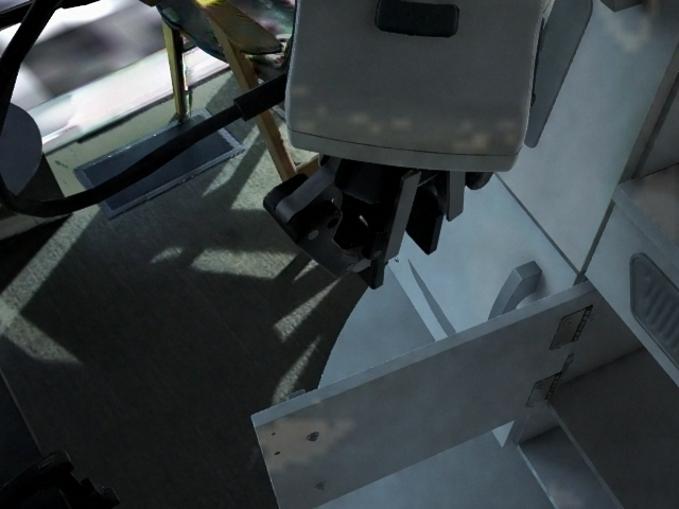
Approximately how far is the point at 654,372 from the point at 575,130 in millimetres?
297

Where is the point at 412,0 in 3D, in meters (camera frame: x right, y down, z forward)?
(0.019, -0.067, 0.185)

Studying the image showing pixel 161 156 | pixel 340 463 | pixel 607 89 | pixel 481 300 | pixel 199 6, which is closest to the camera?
pixel 161 156

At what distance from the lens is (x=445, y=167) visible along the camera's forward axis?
18.8 centimetres

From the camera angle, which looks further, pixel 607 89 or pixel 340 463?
pixel 340 463

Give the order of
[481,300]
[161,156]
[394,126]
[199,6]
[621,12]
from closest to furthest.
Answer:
[394,126] → [161,156] → [621,12] → [481,300] → [199,6]

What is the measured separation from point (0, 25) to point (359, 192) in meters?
0.145

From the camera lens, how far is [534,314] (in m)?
0.453

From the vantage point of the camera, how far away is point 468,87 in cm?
17.8

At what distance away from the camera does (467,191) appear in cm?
57.7

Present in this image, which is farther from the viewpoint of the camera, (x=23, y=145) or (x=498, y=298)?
(x=23, y=145)

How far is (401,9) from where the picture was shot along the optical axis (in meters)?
0.183

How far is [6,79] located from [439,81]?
0.100 metres

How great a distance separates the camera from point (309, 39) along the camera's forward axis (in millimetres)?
185

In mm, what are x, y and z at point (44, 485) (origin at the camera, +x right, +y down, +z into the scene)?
(-252, 197, 602)

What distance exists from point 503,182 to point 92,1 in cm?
33.9

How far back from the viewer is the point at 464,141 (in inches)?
7.04

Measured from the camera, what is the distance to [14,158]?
5.142ft

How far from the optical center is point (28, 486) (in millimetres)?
591

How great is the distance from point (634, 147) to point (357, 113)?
25.0 centimetres

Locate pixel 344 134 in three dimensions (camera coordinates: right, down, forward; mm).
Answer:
(1, -31, 182)

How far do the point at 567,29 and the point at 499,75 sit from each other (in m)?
0.241

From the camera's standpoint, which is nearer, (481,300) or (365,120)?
(365,120)
